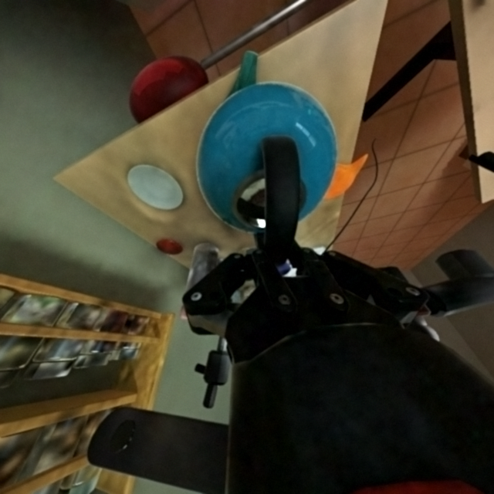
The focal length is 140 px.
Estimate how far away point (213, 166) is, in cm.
16.8
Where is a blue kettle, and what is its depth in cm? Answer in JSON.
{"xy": [234, 149], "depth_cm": 15.1}
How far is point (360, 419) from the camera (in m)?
0.024
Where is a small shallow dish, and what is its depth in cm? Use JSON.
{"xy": [164, 187], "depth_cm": 29.1}
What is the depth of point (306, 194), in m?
0.183
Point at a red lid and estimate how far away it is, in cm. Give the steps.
Location: (171, 248)
Edges: (156, 247), (182, 247)
Apparent span = 182 − 156 = 26 px
True span ≈ 7.6 cm
Distance = focal length × true span ÷ apparent span = 140 × 7.6 ÷ 26 = 40.9 cm
